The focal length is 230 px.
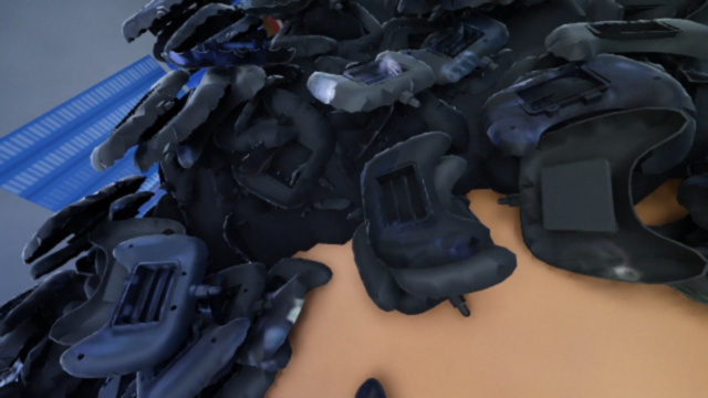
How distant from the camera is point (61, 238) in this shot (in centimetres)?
25.0

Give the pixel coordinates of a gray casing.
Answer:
(384, 85)

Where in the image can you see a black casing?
[397, 239]

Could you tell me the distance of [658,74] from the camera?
16.9cm

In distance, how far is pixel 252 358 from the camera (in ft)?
0.665

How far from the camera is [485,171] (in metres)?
0.256

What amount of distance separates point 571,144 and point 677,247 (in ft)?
0.313

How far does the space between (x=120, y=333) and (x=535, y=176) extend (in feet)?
1.284

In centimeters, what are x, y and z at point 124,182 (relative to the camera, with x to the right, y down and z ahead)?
(-24.9, -1.7, 24.7)

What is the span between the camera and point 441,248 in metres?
0.164

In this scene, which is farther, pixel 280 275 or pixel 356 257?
pixel 280 275

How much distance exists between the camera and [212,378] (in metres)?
0.189

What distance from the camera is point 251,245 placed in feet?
1.008

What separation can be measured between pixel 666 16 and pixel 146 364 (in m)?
0.614

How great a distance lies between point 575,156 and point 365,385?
0.261 m

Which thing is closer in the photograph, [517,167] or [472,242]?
[472,242]

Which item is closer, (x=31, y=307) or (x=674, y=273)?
(x=674, y=273)

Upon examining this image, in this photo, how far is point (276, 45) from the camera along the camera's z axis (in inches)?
11.18

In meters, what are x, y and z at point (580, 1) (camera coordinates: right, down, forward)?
(0.282, -0.246, 0.284)
